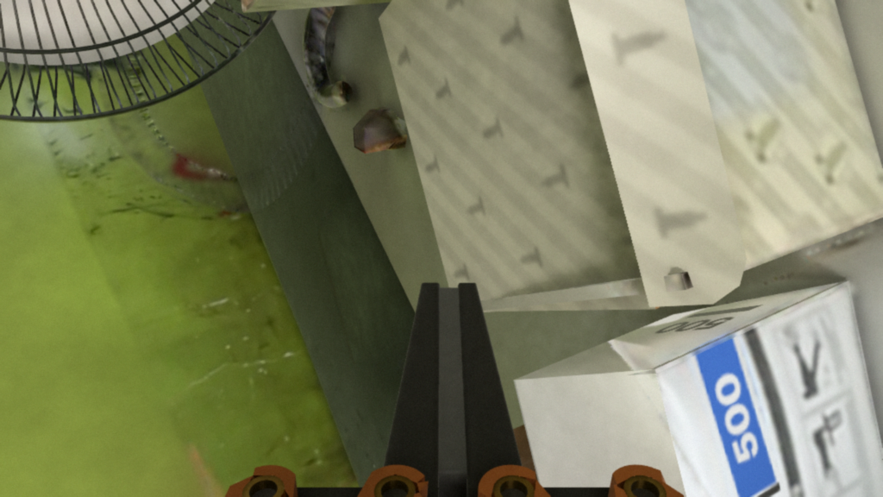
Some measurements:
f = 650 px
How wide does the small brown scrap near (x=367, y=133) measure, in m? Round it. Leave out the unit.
0.04
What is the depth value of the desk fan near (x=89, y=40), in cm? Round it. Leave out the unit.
35
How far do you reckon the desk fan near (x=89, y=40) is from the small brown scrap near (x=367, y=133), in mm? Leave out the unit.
183
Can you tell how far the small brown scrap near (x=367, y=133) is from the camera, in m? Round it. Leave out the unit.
0.47
